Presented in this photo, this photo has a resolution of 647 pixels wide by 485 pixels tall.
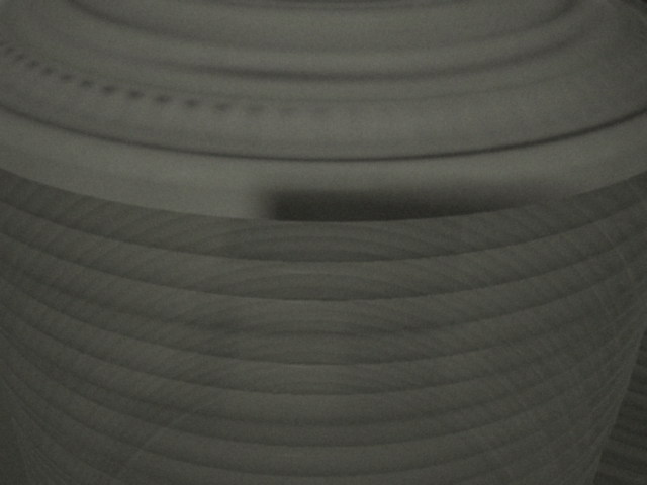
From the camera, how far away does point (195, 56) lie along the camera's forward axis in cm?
6.3

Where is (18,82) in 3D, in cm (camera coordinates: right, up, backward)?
(-2.9, 1.5, -6.6)

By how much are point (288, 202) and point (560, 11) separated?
0.139ft

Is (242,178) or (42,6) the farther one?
(42,6)

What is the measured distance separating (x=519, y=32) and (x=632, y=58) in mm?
13

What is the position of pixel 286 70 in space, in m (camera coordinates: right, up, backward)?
(-0.003, 0.015, -0.062)

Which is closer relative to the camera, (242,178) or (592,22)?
(242,178)

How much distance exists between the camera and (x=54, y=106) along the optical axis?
2.44 inches

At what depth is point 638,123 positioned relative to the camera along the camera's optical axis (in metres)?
0.06

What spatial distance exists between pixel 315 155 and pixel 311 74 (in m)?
0.01

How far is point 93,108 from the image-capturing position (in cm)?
6.1

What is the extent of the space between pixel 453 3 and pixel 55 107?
39 millimetres

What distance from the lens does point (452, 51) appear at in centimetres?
6.4

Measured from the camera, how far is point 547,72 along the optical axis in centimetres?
6.6

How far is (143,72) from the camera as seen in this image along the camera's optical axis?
0.06 metres

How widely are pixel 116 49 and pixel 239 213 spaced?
0.080 ft

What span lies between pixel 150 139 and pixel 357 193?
1.8 cm

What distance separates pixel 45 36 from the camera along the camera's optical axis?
71mm

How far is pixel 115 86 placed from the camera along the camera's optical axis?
0.202 ft

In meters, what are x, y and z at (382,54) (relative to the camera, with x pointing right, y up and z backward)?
(0.005, 0.017, -0.063)

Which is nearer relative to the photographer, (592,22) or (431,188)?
(431,188)
